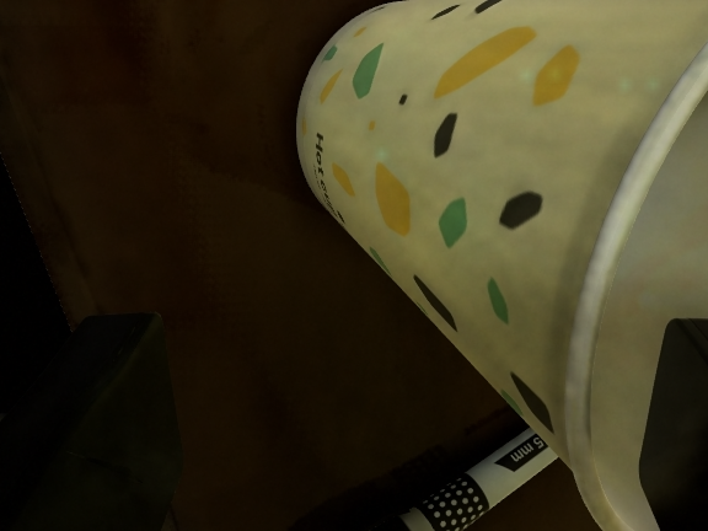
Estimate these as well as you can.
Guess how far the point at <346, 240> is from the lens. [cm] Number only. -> 18.3
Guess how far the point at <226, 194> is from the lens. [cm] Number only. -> 16.3
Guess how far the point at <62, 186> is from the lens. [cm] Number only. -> 14.5
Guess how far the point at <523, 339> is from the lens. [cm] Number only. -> 8.3
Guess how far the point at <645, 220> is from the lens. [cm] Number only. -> 15.1
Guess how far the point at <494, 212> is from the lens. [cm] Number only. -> 8.6
